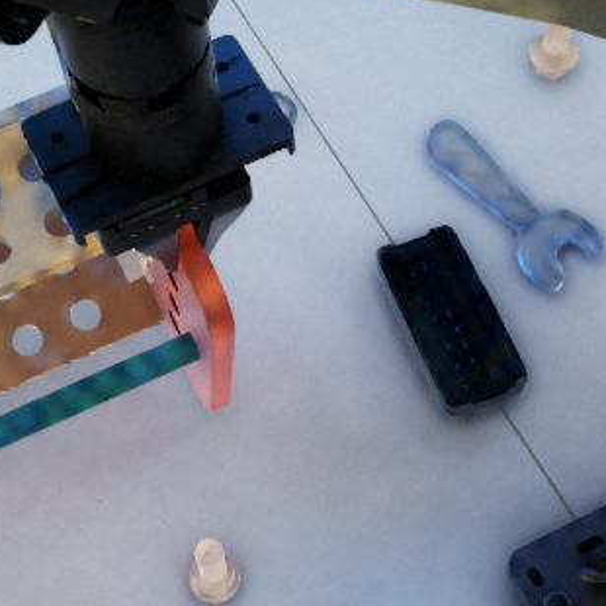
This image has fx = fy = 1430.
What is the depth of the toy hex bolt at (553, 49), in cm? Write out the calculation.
Actual span ≈ 3.2 cm
Edges: (529, 62), (572, 40)
Span in pixels = √((572 - 529)² + (62 - 40)²) = 48 px
Distance = focal length × actual span / span in pixels = 1430 × 3.2 / 48 = 95.3 cm
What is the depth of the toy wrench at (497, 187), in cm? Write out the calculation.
Actual span ≈ 11.2 cm
Edges: (435, 125), (558, 248)
Span in pixels = √((558 - 435)² + (248 - 125)²) = 174 px
Distance = focal length × actual span / span in pixels = 1430 × 11.2 / 174 = 92.0 cm
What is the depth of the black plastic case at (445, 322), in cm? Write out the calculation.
Actual span ≈ 5.4 cm
Edges: (408, 341), (492, 300)
Span in pixels = √((492 - 408)² + (341 - 300)²) = 93 px
Distance = focal length × actual span / span in pixels = 1430 × 5.4 / 93 = 83.0 cm
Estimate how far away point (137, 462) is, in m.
0.813
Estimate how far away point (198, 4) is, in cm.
49.8
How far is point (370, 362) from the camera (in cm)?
83.5
